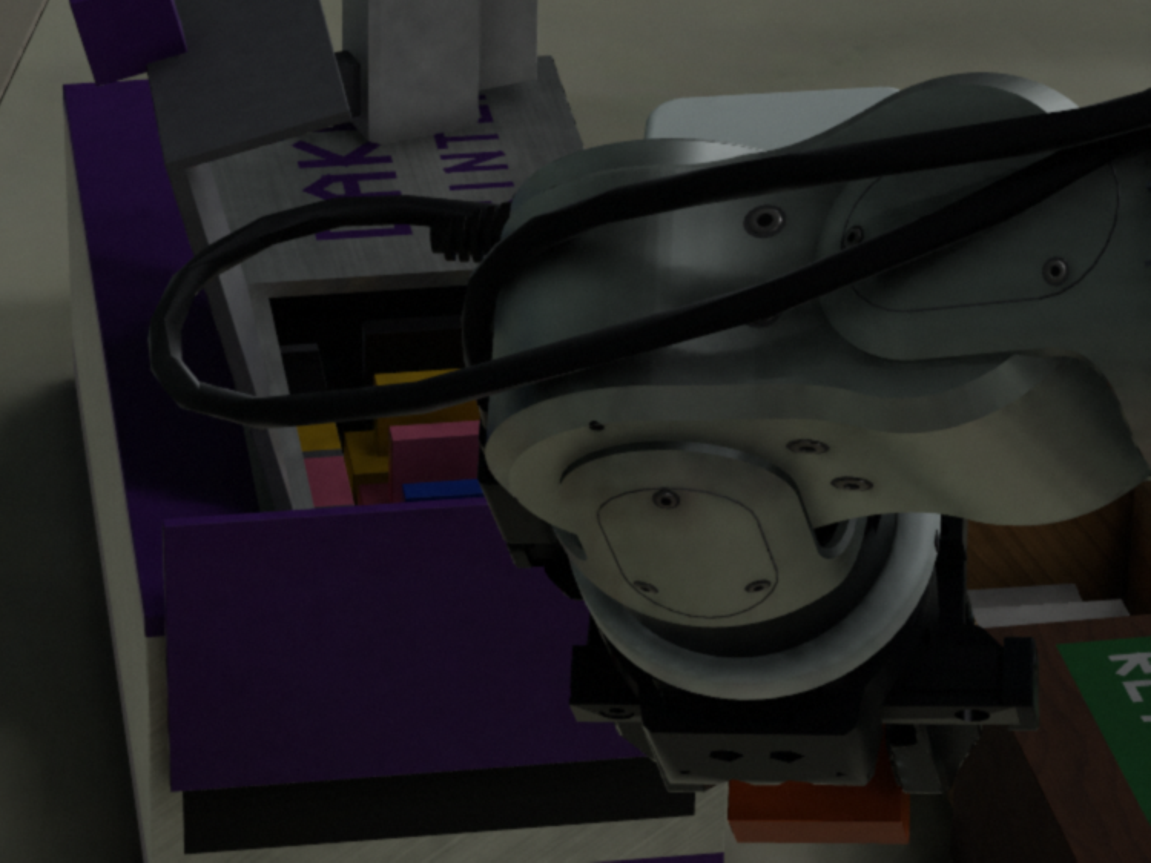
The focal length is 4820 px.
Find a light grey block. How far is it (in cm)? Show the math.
Position in the image: (402, 82)
Edge pixels: (339, 50), (536, 15)
Span in pixels = sqrt((536 - 339)^2 + (50 - 15)^2) = 200 px
Real span: about 4.8 cm
Depth = focal length * real span / span in pixels = 4820 * 4.8 / 200 = 115.7 cm
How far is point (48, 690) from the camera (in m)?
1.084
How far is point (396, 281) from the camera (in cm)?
108.4
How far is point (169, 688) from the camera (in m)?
0.967
